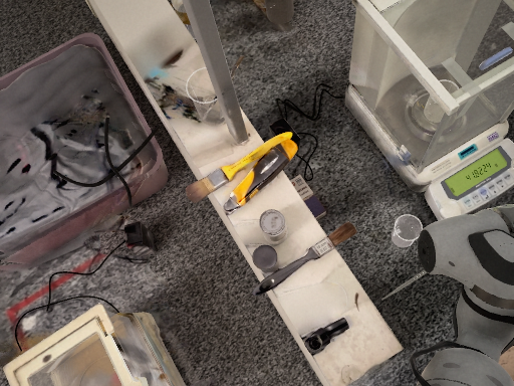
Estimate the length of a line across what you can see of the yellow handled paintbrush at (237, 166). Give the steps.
Real span ≈ 20.3 cm
Edge pixels: (187, 197), (292, 134)
Apparent span = √((292 - 187)² + (197 - 134)²) = 122 px
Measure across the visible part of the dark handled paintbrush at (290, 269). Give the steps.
Real span ≈ 18.8 cm
Edge pixels: (254, 294), (354, 226)
Apparent span = √((354 - 254)² + (294 - 226)²) = 121 px
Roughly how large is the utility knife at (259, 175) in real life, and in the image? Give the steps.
Real span ≈ 16.0 cm
Edge pixels: (225, 210), (294, 141)
Apparent span = √((294 - 225)² + (210 - 141)²) = 98 px
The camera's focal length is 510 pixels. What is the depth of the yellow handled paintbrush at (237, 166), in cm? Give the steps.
Distance = focal length · real span / apparent span = 510 · 20.3 / 122 = 84.9 cm
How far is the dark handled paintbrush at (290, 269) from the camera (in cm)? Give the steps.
Distance = focal length · real span / apparent span = 510 · 18.8 / 121 = 79.2 cm
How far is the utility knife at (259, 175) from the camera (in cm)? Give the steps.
Distance = focal length · real span / apparent span = 510 · 16.0 / 98 = 83.3 cm
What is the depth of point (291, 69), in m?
1.19
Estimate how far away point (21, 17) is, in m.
1.33
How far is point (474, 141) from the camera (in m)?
0.99
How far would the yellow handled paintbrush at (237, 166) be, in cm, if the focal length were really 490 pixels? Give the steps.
Distance = focal length · real span / apparent span = 490 · 20.3 / 122 = 81.5 cm
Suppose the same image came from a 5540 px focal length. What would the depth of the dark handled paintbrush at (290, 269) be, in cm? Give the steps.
Distance = focal length · real span / apparent span = 5540 · 18.8 / 121 = 860.8 cm
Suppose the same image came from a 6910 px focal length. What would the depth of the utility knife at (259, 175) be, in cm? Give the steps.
Distance = focal length · real span / apparent span = 6910 · 16.0 / 98 = 1128.2 cm
